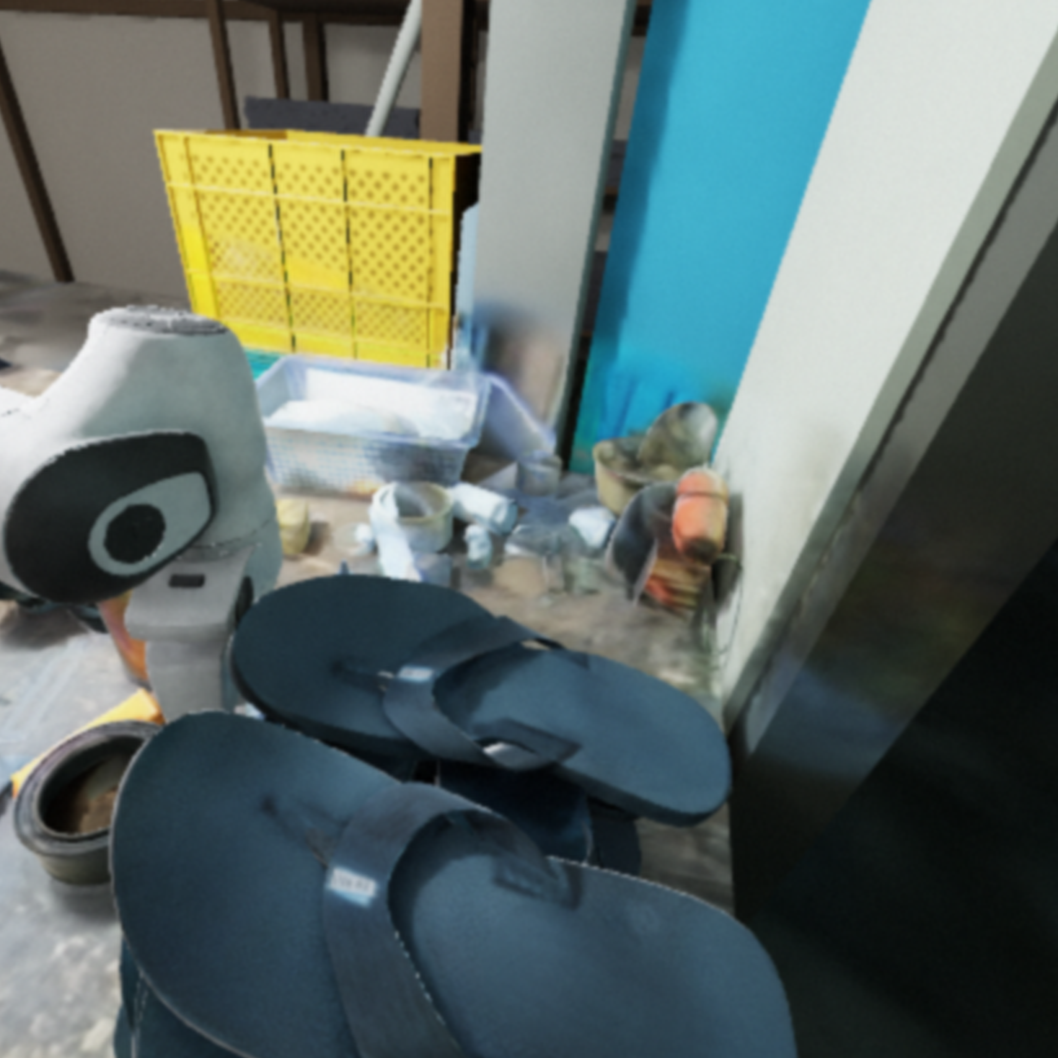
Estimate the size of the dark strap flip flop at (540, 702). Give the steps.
Real size ≈ 28.3 cm
Edges: (235, 626), (728, 749)
Size in the image = √((728 − 235)² + (749 − 626)²) = 508 px
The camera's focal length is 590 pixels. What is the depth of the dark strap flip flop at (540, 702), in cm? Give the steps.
Distance = focal length × real size ÷ size in the image = 590 × 28.3 ÷ 508 = 32.9 cm
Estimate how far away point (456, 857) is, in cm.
24.5
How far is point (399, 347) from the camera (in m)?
0.975
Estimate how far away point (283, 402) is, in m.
0.921
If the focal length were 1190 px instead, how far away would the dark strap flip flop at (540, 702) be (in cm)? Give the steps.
Distance = focal length × real size ÷ size in the image = 1190 × 28.3 ÷ 508 = 66.3 cm
